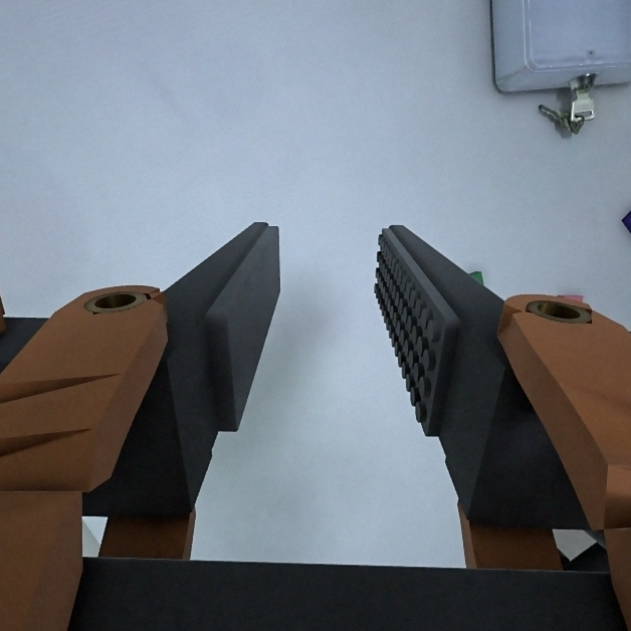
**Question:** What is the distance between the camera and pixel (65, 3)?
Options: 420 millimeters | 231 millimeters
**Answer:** 231 millimeters

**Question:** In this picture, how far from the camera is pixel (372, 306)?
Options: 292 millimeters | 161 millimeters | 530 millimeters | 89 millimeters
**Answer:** 292 millimeters

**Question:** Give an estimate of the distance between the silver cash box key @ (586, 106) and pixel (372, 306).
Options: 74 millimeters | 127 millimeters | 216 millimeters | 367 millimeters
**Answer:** 216 millimeters

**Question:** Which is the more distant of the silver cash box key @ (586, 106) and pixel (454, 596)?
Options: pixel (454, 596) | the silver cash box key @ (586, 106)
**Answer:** the silver cash box key @ (586, 106)

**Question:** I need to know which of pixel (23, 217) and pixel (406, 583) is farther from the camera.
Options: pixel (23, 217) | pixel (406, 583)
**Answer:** pixel (23, 217)

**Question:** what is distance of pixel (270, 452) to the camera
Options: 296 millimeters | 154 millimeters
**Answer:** 296 millimeters

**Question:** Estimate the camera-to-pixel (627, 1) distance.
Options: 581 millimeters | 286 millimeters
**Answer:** 286 millimeters

